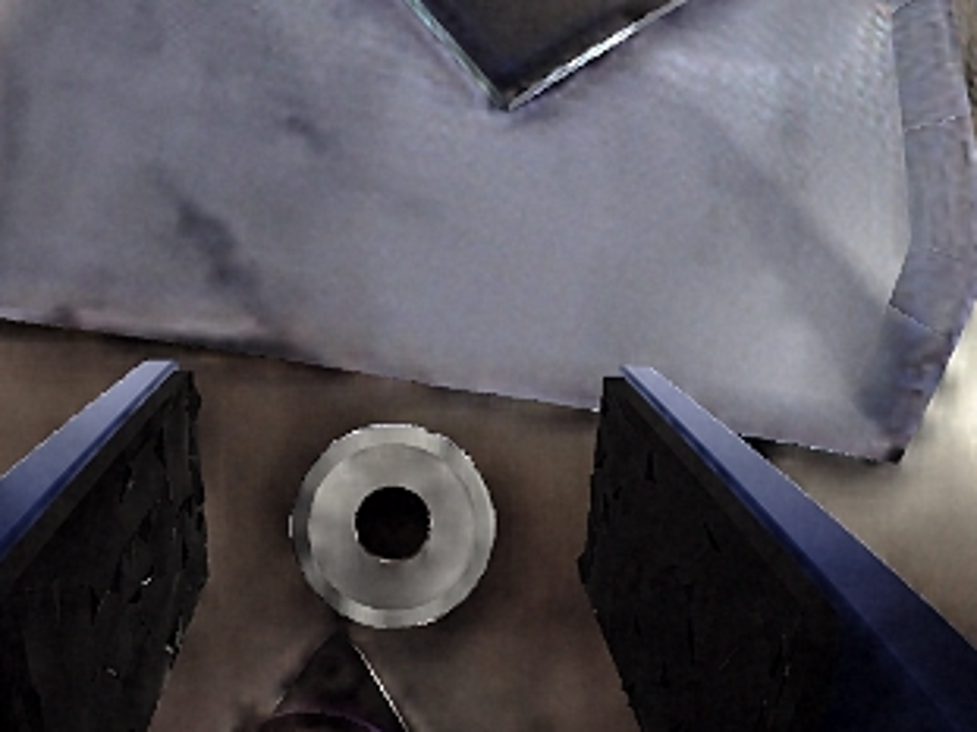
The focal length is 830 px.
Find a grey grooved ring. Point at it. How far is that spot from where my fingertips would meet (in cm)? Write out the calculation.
Where the fingertips would meet: pixel (397, 479), depth: about 9.2 cm
Grey grooved ring: pixel (460, 535), depth: about 10.2 cm
Ahead = object depth - fingertip depth = 10.2 - 9.2 = 1.0 cm
Right of the fingertips: about 0.8 cm
Down from the fingertips: about 0.7 cm
Distance = sqrt(ahead^2 + right^2 + down^2) = sqrt(1.0^2 + 0.8^2 + 0.7^2) = 1.5 cm
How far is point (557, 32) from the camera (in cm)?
10.5
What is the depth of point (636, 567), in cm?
7.2
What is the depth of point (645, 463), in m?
0.069
